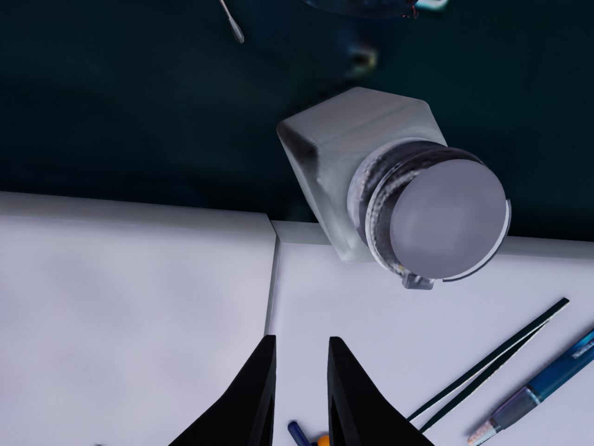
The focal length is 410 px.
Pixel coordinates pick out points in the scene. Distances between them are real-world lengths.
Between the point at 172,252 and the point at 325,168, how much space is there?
87 millimetres

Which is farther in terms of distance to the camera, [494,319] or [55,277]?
[494,319]

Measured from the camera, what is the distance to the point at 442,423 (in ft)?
0.832

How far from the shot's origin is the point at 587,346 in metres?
0.243

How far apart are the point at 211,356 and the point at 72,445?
8.3cm

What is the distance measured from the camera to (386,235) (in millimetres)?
134

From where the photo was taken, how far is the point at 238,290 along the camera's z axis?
20.4cm

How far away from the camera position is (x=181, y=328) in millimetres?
203

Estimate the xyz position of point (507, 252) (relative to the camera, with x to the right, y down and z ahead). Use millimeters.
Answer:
(119, 17, 231)

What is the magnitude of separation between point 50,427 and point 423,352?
19.9 centimetres

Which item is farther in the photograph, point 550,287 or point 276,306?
point 550,287

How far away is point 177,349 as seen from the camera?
8.09 inches

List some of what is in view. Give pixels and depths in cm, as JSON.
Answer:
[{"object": "blue pen", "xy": [570, 361], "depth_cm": 24.6}, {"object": "tweezers", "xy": [508, 350], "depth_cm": 24.4}, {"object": "cotton swab", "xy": [235, 26], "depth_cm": 21.3}]

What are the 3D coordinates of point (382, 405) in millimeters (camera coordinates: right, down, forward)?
(16, 34, 76)

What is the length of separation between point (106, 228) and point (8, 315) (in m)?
0.060

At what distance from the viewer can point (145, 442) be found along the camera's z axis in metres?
0.217

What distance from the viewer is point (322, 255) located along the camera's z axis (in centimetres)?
20.5

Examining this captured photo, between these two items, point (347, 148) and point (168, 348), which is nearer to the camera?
point (347, 148)
